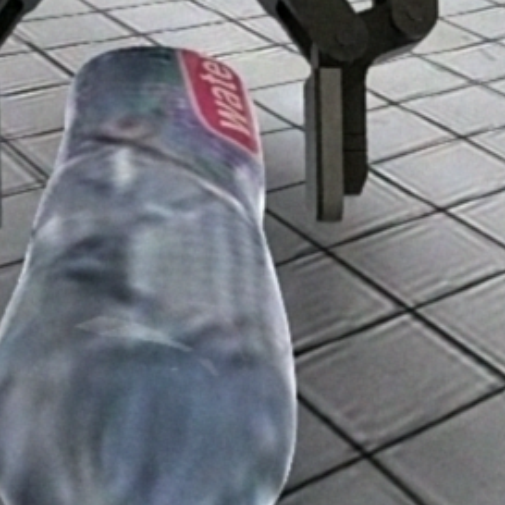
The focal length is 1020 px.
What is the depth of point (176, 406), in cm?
17.0
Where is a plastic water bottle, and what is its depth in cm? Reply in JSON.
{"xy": [185, 372], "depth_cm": 16.9}
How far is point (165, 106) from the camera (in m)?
0.26
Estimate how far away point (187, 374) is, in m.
0.17
